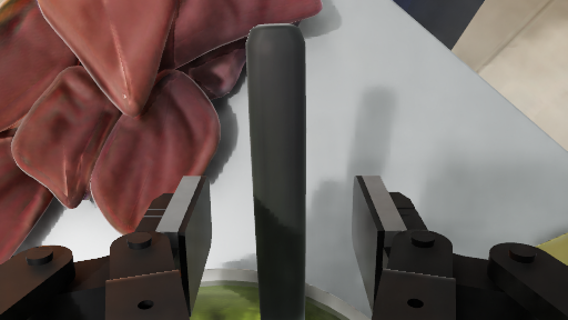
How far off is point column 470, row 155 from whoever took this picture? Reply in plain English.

Maybe 0.276m.

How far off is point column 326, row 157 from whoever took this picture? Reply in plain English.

Maybe 0.276m.

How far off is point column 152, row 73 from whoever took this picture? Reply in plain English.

Maybe 0.241m.

